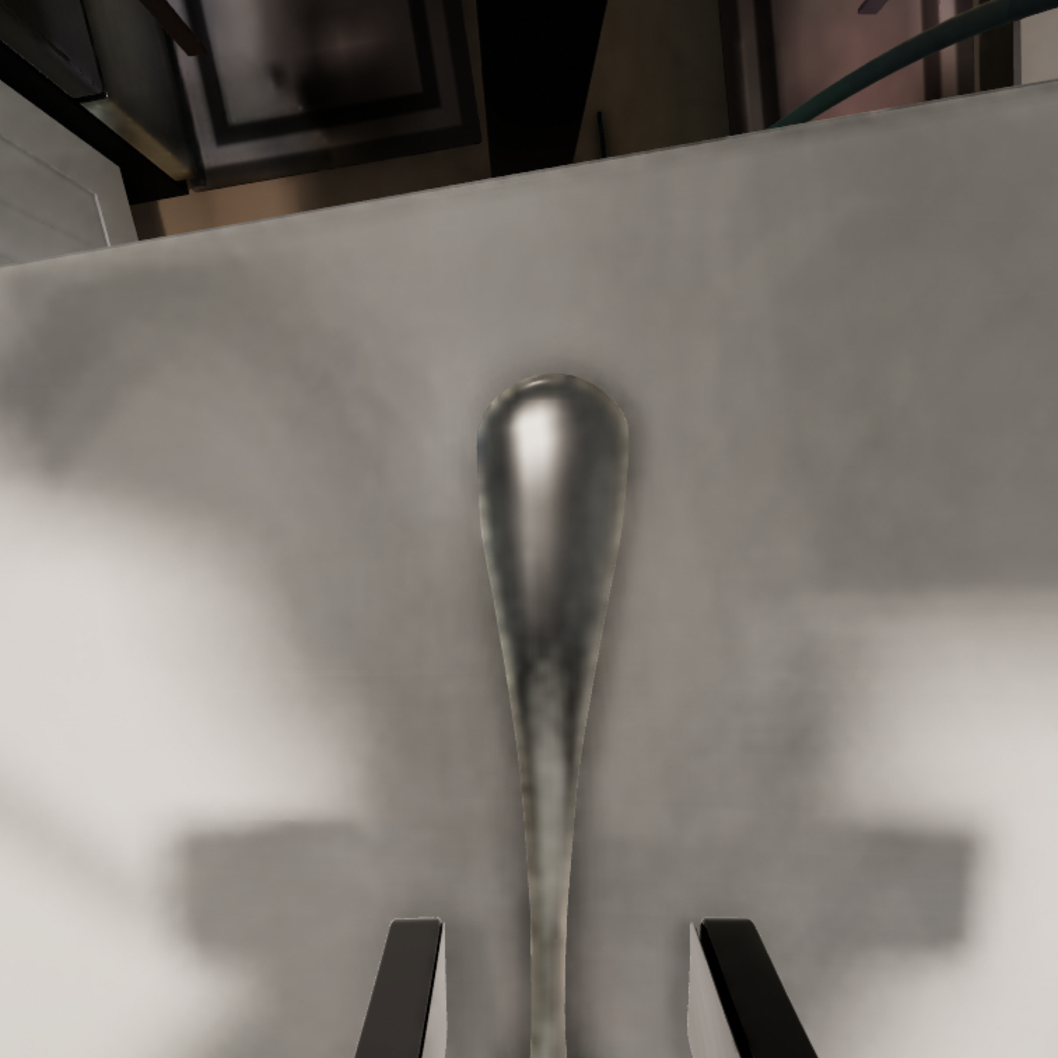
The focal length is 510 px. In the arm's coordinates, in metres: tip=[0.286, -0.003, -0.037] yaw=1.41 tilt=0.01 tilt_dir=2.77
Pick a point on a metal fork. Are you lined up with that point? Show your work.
Metal fork: pixel (547, 476)
Where the gripper would land: (557, 891)
Gap right in the image ≈ -0.002 m
Gap up in the image ≈ 0.071 m
Image right, in the arm's axes = (cos(yaw), sin(yaw)) = (cos(1.41), sin(1.41)) = (0.160, 0.987)
Image up, in the arm's axes = (-sin(yaw), cos(yaw)) = (-0.987, 0.160)
Move = gap right × image right + gap up × image up = -0.002 × (0.160, 0.987) + 0.071 × (-0.987, 0.160) = (-0.070, 0.009) m
Target = tip + move = (0.286, -0.003) + (-0.070, 0.009) = (0.216, 0.006) m
Length of the move = √((-0.070)² + 0.009²) = 0.071 m
Lined up (within 0.02 m)? 0.071 ≥ 0.02, so no
